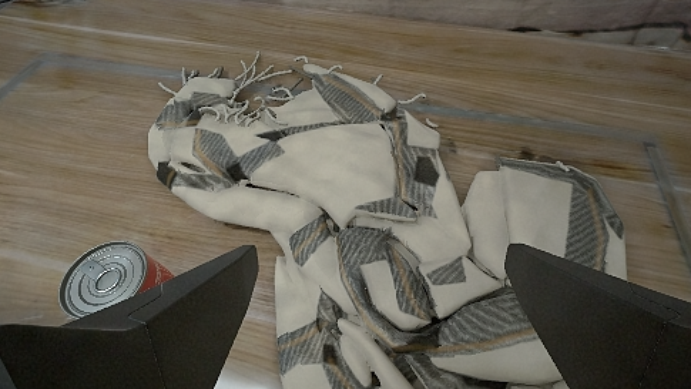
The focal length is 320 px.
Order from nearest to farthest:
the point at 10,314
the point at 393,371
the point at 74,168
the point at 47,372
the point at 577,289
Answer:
the point at 47,372 → the point at 577,289 → the point at 393,371 → the point at 10,314 → the point at 74,168

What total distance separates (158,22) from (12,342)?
814 mm

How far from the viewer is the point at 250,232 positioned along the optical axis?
39.7cm

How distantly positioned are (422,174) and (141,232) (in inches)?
13.90

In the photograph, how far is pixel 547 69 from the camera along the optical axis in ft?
1.866

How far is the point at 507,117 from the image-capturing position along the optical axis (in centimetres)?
50.2

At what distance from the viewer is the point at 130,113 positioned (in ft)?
1.722

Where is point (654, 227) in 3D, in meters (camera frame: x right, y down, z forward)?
(0.387, 0.042, 0.387)

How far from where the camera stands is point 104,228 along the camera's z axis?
1.330ft

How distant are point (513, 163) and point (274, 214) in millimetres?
323

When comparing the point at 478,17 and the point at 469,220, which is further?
the point at 478,17

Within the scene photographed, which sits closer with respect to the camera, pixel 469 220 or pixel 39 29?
pixel 469 220

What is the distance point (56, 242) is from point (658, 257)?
724mm

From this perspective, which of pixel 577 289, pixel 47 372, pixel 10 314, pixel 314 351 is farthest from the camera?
pixel 10 314

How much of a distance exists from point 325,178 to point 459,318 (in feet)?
0.669

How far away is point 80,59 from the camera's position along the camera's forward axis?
24.04 inches

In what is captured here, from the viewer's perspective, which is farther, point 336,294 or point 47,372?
point 336,294

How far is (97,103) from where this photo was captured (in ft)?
1.771

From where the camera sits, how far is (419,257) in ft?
1.129

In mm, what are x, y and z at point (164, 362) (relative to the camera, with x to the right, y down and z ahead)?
(-37, 34, 64)

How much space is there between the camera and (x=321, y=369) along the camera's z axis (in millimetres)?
291

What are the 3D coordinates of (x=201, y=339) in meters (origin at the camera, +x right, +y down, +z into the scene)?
(-0.035, 0.035, 0.077)

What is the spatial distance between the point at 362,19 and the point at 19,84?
0.630 metres
